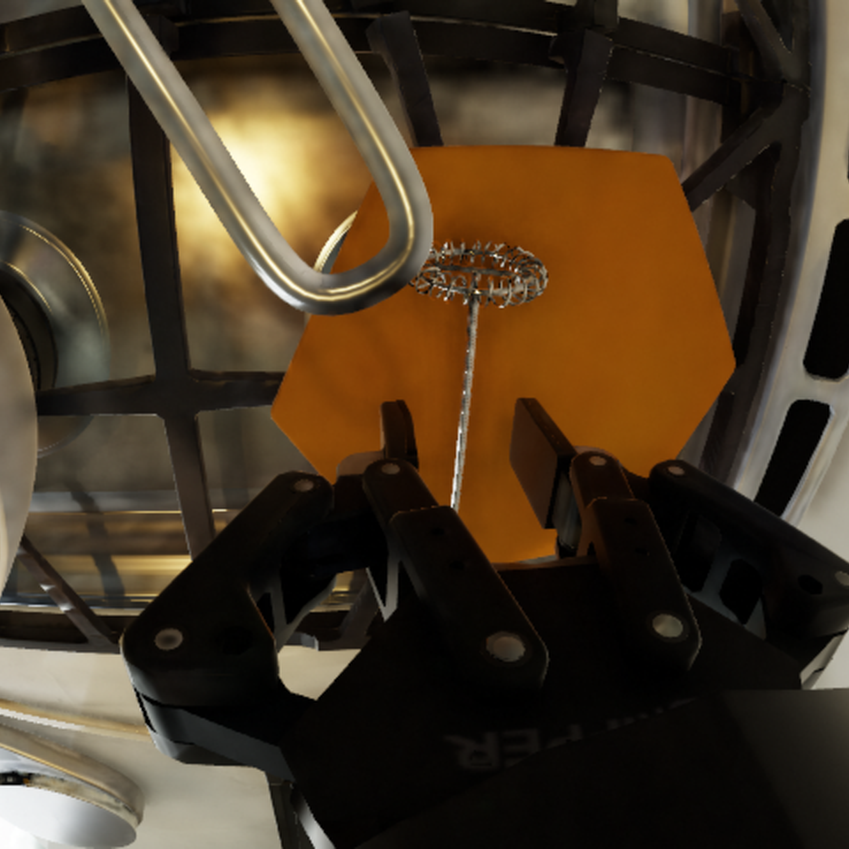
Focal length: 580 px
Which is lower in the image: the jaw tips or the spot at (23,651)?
The spot at (23,651) is lower in the image.
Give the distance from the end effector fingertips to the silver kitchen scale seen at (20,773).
From the fingertips, the distance to the silver kitchen scale seen at (20,773) comes to 447 millimetres.
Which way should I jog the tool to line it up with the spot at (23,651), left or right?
To line up with the spot at (23,651), the gripper must shift left.
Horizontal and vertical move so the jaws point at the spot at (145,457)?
To line the gripper up with the spot at (145,457), it should move 140 millimetres to the left and 68 millimetres down.
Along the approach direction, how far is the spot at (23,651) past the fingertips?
The approach-axis offset between the TCP and the spot at (23,651) is 80 millimetres.
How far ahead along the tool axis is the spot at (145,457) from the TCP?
Along where the gripper points, the separation between its tips and the spot at (145,457) is 111 millimetres.
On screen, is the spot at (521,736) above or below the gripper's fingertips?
In the photo, the spot at (521,736) is below the gripper's fingertips.
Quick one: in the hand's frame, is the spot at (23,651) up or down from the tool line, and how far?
In the gripper frame, the vertical correction needed to align with the spot at (23,651) is 202 millimetres down.
